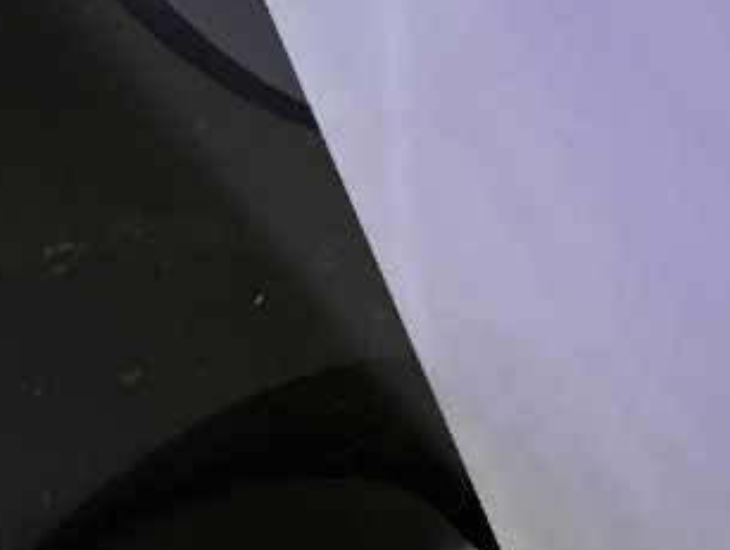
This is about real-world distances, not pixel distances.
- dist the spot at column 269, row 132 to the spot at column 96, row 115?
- Around 2.5 centimetres.
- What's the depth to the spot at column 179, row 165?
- 21.3 centimetres, roughly.
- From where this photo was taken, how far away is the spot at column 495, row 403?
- The spot at column 495, row 403 sits about 7.6 centimetres away.
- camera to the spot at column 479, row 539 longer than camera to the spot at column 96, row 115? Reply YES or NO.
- YES
